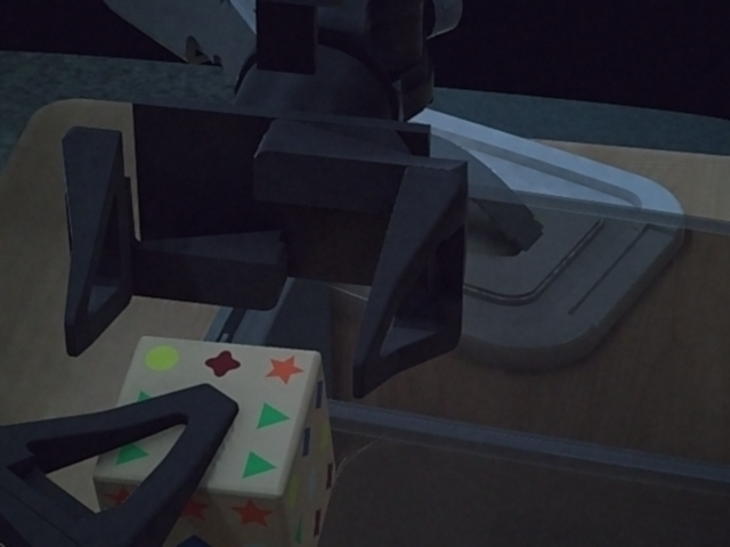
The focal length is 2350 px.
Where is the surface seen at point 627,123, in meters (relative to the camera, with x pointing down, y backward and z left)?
(-0.154, -2.413, -0.270)

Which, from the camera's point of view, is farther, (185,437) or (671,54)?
(671,54)

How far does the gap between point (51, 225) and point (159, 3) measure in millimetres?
283

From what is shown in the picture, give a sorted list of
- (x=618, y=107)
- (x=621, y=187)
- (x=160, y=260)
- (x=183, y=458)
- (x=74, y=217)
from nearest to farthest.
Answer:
(x=183, y=458)
(x=74, y=217)
(x=160, y=260)
(x=621, y=187)
(x=618, y=107)

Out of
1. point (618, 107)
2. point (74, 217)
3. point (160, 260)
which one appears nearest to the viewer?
point (74, 217)

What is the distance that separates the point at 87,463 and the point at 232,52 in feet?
0.754

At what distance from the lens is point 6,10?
2.189m

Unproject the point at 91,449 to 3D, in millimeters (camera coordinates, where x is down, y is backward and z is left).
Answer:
(50, -668, 78)

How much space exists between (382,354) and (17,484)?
0.150 m

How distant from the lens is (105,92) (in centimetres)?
245.7

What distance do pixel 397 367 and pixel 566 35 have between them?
4.551 feet

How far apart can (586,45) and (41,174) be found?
97.3cm

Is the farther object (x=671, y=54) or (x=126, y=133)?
(x=671, y=54)

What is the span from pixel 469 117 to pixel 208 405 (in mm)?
1760

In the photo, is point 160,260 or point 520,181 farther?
point 520,181

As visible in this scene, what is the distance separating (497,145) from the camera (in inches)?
48.38

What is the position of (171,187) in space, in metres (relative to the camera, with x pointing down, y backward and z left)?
(-0.030, -0.814, 0.067)

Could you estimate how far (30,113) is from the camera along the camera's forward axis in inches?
95.37

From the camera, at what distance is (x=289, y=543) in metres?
0.674

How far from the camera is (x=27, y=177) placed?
122.5 cm

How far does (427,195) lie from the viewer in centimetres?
75.5

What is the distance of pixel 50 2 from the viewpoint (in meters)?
2.180

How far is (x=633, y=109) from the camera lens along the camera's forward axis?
243.5 cm
